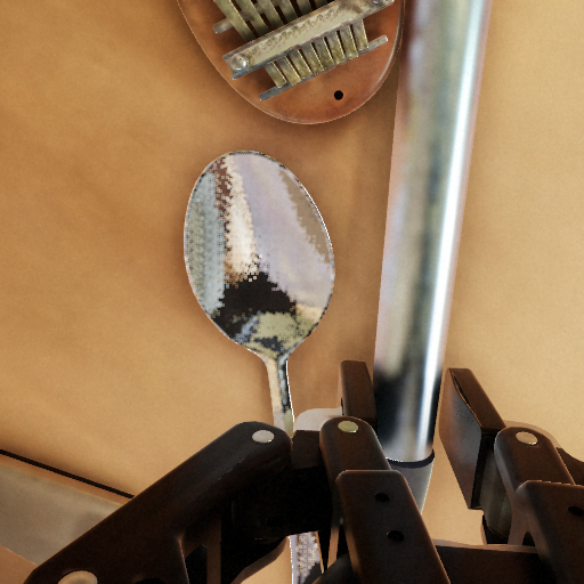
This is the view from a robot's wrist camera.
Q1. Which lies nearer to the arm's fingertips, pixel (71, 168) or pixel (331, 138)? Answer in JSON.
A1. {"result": "pixel (331, 138)"}

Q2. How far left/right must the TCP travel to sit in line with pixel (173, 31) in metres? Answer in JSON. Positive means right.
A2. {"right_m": -0.064}

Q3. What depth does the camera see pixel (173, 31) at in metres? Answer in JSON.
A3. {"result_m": 0.155}

